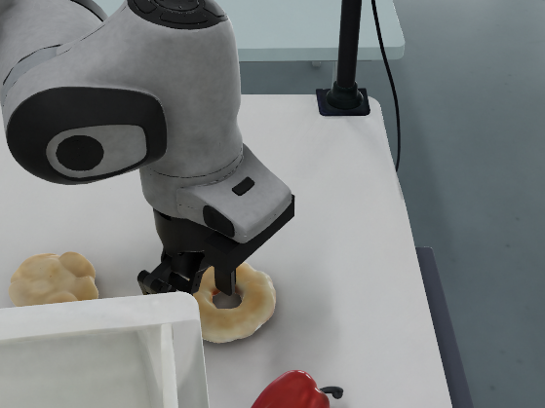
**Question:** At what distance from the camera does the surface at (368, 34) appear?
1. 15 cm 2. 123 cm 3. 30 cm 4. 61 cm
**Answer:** 2

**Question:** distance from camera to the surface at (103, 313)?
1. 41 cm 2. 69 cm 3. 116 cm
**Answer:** 1

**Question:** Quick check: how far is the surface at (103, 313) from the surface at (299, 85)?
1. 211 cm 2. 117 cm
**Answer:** 1

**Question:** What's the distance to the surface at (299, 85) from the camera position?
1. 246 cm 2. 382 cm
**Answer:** 1

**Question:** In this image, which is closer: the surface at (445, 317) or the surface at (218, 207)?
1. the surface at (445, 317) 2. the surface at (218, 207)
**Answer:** 2

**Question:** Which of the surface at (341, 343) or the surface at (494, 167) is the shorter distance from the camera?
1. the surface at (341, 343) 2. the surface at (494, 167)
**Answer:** 1

